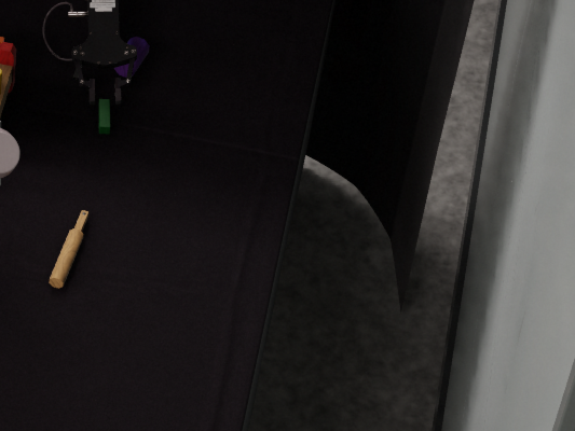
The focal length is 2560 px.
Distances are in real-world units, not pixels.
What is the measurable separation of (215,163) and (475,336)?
0.466 m

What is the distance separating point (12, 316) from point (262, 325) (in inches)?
12.77

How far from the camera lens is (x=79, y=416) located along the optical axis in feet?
10.527

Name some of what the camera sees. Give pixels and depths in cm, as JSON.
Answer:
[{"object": "square peg", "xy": [104, 124], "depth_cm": 352.1}, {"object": "handle", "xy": [70, 249], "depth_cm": 336.1}]

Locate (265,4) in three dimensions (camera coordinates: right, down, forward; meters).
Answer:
(-0.031, -0.307, 3.738)

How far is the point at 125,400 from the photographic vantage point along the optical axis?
3234 millimetres

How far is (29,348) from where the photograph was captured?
327.0 cm

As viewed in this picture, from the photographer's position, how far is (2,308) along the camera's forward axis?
3.307 meters

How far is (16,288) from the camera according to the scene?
333.2 centimetres

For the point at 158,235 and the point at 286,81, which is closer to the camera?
the point at 158,235

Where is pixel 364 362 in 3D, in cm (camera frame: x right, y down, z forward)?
(12.8, 24.5, 427.0)

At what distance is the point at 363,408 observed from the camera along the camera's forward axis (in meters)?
4.205

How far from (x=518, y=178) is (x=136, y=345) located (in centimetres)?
54.8

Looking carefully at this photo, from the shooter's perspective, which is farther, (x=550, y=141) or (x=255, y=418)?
(x=255, y=418)

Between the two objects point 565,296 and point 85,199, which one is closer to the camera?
point 565,296

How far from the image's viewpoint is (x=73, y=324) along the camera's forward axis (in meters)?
3.304

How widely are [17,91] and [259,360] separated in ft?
1.664

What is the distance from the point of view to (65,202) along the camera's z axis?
344.0cm
